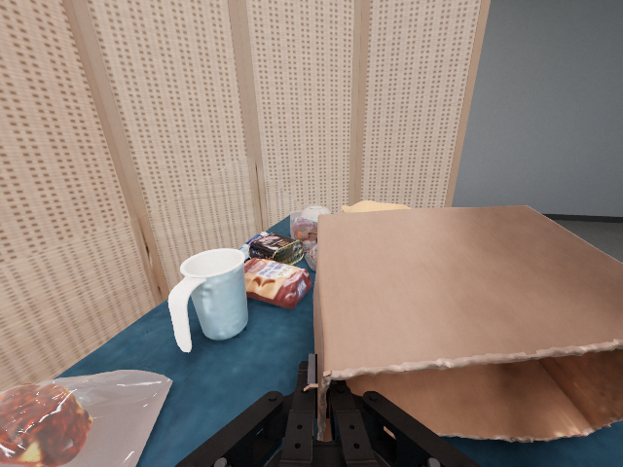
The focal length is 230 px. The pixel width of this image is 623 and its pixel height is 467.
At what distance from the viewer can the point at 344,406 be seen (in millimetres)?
123

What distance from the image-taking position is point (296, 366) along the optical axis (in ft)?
0.892

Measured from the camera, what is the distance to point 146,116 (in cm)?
83.5

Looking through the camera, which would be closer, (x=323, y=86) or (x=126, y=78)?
(x=126, y=78)

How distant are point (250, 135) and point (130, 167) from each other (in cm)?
47.3

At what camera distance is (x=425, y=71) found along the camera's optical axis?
1003mm

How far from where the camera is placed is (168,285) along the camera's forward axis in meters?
1.050

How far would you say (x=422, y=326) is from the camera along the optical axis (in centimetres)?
12.5

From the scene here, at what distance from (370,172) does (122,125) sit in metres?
1.055

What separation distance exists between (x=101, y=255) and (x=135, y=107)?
1.782ft

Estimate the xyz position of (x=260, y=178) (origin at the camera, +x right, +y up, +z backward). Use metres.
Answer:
(-0.245, 0.264, -1.087)

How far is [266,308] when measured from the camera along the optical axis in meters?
0.372

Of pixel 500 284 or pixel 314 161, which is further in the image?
pixel 314 161

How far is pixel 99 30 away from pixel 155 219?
63.0 cm

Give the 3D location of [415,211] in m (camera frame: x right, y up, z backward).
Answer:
(0.106, 0.022, -0.231)

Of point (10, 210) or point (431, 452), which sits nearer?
point (431, 452)

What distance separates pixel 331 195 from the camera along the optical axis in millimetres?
1202
